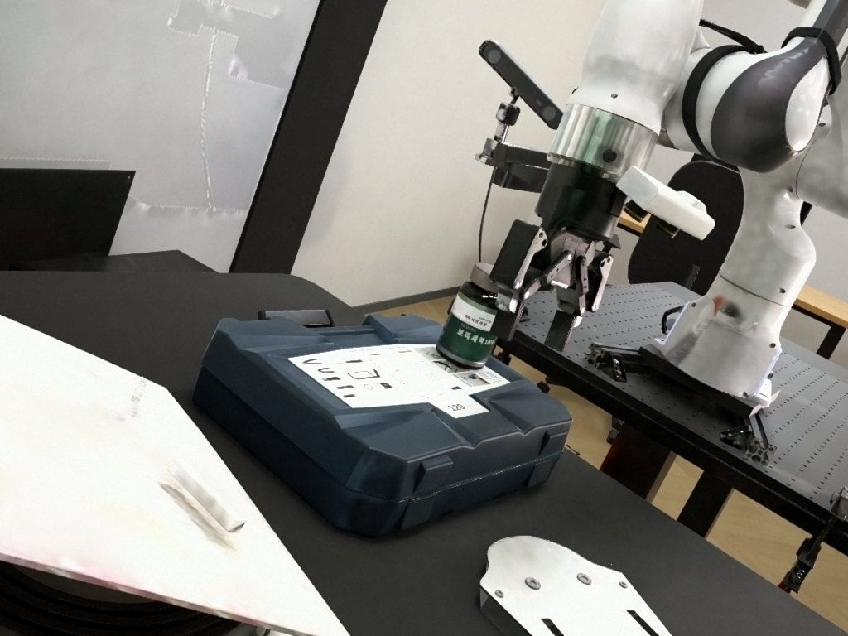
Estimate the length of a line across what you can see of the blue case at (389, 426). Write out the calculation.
Actual span ≈ 34.6 cm
Edge pixels: (219, 321), (501, 496)
Span in the image = √((501 − 219)² + (496 − 321)²) = 332 px
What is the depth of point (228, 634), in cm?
43.3
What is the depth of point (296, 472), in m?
0.827
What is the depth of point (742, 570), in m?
1.056
